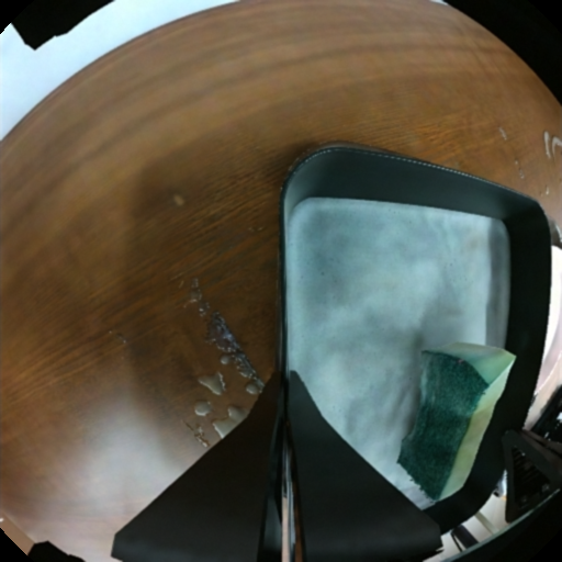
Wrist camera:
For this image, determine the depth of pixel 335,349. 12.1 cm
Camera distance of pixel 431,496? 8.9 cm
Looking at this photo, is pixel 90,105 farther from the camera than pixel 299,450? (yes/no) yes
